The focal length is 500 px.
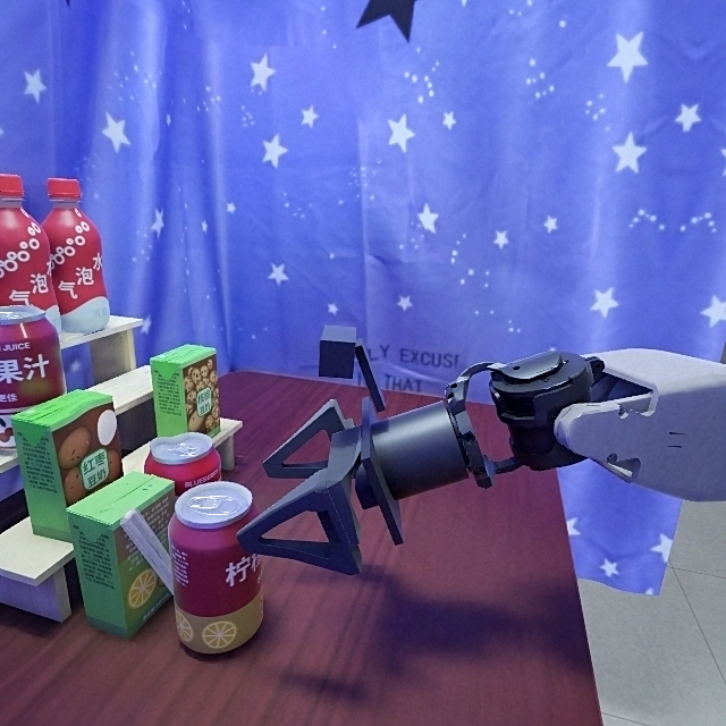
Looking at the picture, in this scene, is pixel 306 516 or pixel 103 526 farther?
pixel 306 516

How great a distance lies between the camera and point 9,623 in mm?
390

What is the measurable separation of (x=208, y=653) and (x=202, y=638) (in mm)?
23

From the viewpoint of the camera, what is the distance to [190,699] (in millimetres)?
336

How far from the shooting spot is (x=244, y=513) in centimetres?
35.1

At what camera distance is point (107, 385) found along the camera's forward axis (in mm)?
575

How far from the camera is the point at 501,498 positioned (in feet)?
1.93

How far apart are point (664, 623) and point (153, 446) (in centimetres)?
152.1

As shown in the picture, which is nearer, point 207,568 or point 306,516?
point 207,568

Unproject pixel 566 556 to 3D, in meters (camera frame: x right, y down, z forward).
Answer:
(0.203, 0.193, 0.493)

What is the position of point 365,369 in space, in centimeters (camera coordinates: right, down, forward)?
(0.2, 0.4, 32.4)

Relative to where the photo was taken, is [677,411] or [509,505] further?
[509,505]

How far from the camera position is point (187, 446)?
1.459ft

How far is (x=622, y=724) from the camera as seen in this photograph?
109.2 centimetres

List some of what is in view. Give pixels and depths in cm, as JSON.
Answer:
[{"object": "red can", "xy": [203, 567], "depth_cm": 33.9}, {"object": "green drink carton", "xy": [192, 403], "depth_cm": 53.3}, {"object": "small green juice box", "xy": [111, 591], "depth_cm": 36.9}]

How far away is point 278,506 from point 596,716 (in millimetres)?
261

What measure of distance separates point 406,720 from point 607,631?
1.28 metres

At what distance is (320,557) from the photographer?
1.015 ft
